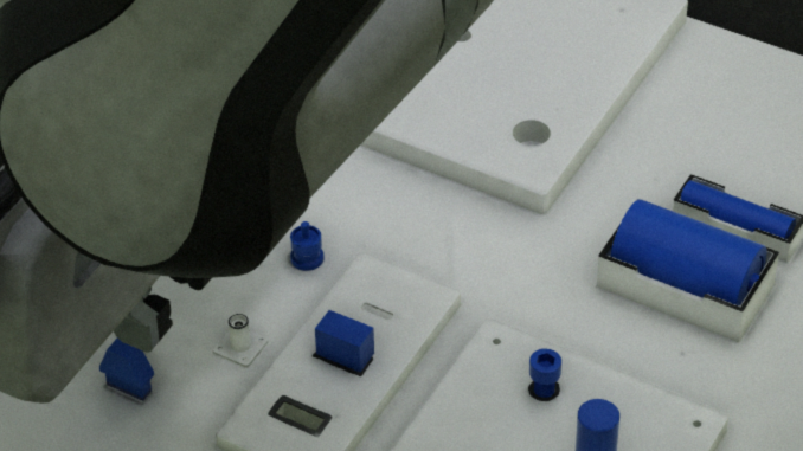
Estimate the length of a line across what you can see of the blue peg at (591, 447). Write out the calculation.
True size: about 1.6 cm
Endpoints: (575, 446), (616, 449)
Apparent size = sqrt((616 - 575)^2 + (449 - 446)^2) = 41 px
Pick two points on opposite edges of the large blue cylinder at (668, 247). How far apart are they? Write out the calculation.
True size: about 6.1 cm
Endpoints: (618, 228), (756, 280)
Apparent size = sqrt((756 - 618)^2 + (280 - 228)^2) = 147 px
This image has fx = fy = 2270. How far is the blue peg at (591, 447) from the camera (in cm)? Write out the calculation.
Depth = focal length * true size / apparent size = 2270 * 1.6 / 41 = 88.6 cm
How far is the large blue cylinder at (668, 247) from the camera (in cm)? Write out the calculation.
Depth = focal length * true size / apparent size = 2270 * 6.1 / 147 = 94.2 cm
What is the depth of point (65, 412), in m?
0.93
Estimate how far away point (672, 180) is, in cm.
101.4
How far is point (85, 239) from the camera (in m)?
0.63
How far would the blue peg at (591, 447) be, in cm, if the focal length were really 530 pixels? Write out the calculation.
Depth = focal length * true size / apparent size = 530 * 1.6 / 41 = 20.7 cm
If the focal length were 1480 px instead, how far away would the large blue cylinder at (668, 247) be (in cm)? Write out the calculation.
Depth = focal length * true size / apparent size = 1480 * 6.1 / 147 = 61.4 cm
